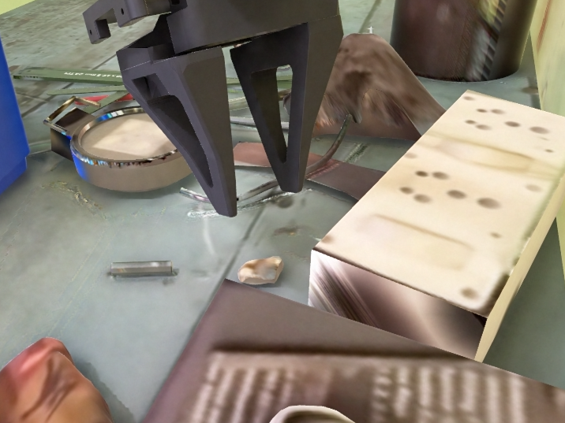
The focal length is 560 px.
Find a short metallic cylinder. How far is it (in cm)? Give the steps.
Location: (114, 269)
Endpoints: (110, 269), (172, 266)
Apparent span = √((172 - 110)² + (269 - 266)²) = 62 px
Real span ≈ 3.4 cm
Distance = focal length · real span / apparent span = 560 · 3.4 / 62 = 30.7 cm
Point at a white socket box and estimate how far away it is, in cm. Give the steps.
Location: (483, 210)
Endpoints: (379, 180), (534, 257)
Apparent span = √((534 - 379)² + (257 - 180)²) = 173 px
Real span ≈ 8.1 cm
Distance = focal length · real span / apparent span = 560 · 8.1 / 173 = 26.2 cm
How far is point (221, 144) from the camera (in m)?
0.230
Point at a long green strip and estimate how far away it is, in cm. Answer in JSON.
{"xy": [110, 89], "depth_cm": 50.8}
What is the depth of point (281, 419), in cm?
16.2
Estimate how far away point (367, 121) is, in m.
0.415
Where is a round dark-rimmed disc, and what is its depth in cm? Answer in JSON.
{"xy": [123, 145], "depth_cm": 38.3}
